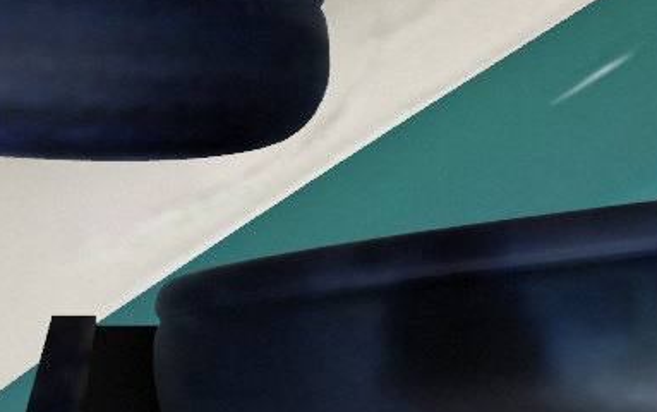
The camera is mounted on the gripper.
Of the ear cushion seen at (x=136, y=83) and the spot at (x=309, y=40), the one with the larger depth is the spot at (x=309, y=40).
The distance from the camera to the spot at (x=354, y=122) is 254 millimeters.
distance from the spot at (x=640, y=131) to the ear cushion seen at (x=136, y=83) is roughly 223 millimeters
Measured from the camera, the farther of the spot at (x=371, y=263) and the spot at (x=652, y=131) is the spot at (x=652, y=131).
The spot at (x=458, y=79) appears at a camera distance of 258 millimeters.
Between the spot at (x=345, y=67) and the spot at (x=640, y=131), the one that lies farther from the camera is the spot at (x=640, y=131).
